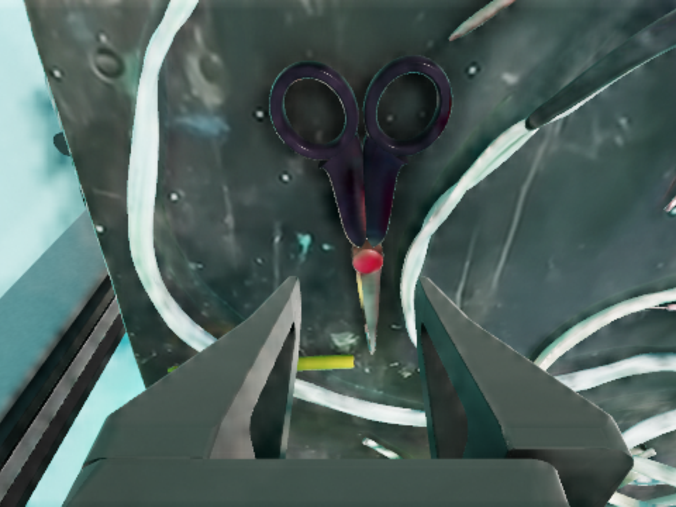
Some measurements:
Report the depth value at the black handled scissors at column 357, row 202. -> 16.4 centimeters
Guess how far the yellow rod at column 335, row 359 is from the lens. -> 22.2 centimeters
How much deeper does the point at column 337, row 389 sit in the image than the point at column 279, row 148? -> 8.1 centimeters
What's the distance to the point at column 433, row 404 from the camera position? -> 12.2 centimeters
Which lies at a shorter distance from the camera: the point at column 665, row 55 or the point at column 592, row 255? -> the point at column 665, row 55
Check whether the point at column 390, row 95 lies at a greater depth than the point at column 57, row 420. -> no
Next, the distance between the point at column 279, row 148 and the black handled scissors at column 357, row 202. -> 3.4 centimeters
